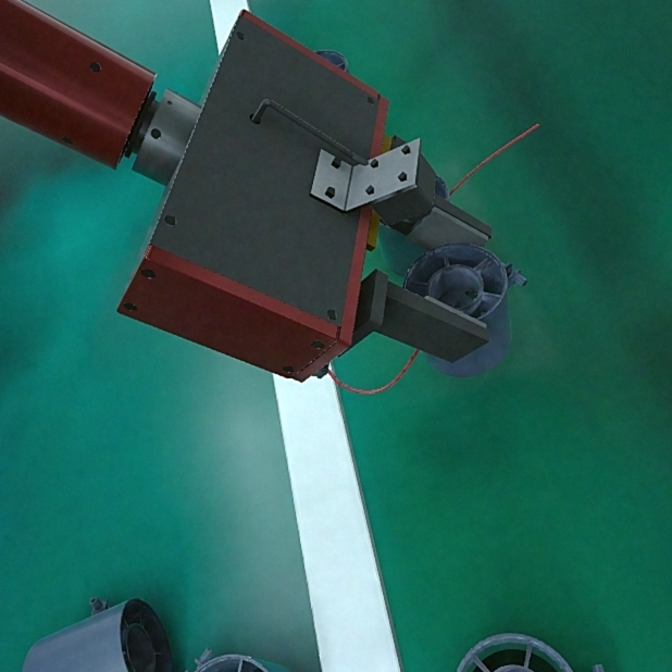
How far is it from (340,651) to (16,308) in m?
0.385

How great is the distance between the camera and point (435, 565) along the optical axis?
34.1 cm

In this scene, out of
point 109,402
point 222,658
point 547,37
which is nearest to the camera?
point 222,658

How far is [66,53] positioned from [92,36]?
0.590 meters

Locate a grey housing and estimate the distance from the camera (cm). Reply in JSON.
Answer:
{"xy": [132, 650], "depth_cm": 34.3}

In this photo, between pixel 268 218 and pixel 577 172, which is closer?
pixel 268 218

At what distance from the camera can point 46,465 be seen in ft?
1.445

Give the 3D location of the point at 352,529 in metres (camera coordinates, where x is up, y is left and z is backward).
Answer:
(-0.109, -0.010, -0.357)

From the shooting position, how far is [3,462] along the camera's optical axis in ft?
1.480

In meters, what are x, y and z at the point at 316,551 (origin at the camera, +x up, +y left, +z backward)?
(-0.121, 0.011, -0.355)

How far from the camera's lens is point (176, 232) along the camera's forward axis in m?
0.226

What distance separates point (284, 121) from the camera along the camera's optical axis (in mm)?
277

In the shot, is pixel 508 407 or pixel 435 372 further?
pixel 435 372

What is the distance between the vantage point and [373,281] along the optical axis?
272mm

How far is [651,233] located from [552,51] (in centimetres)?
21.1

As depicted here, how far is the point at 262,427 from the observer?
1.354 feet

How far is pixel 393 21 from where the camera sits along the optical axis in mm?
613

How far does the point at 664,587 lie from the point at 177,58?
25.36 inches
